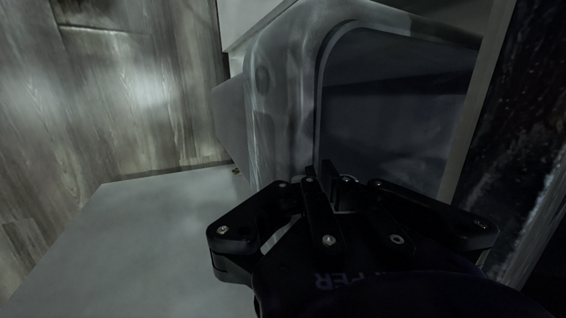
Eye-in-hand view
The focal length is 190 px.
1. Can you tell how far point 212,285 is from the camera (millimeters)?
294 mm
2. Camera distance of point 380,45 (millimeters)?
190 mm
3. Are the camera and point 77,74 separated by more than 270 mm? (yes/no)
yes
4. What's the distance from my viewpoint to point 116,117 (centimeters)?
66.6 cm
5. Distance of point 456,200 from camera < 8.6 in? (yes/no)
yes
